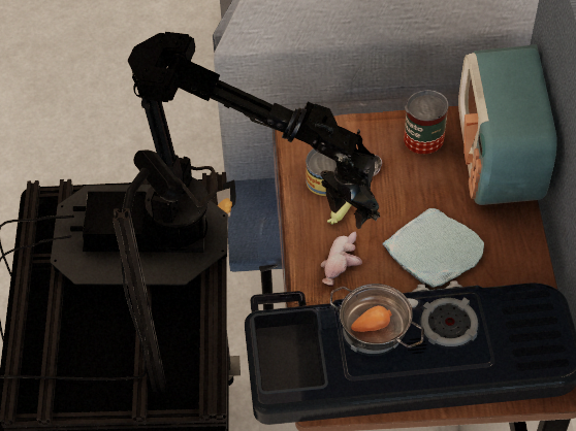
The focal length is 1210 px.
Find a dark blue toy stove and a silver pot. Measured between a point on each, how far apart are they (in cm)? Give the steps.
Dark blue toy stove: pixel (517, 355), depth ≈ 170.0 cm
Silver pot: pixel (371, 298), depth ≈ 175.4 cm
Offset in the image plane ≈ 21.2 cm
Depth offset = 175.4 - 170.0 = 5.4 cm
Distance = √(offset in the image plane² + depth offset²) = √(21.2² + 5.4²) = 21.9 cm
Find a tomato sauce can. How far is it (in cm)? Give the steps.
Position in the image: (422, 106)
Edges: (425, 153), (427, 89)
Size in the image = √((427 - 425)² + (153 - 89)²) = 64 px
Actual size ≈ 10.2 cm
Depth = focal length · actual size / size in the image = 1210 · 10.2 / 64 = 192.8 cm
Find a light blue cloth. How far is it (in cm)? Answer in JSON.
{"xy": [449, 252], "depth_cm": 185.3}
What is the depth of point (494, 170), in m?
1.800
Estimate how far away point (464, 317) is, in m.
1.739
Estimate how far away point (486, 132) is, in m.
1.789
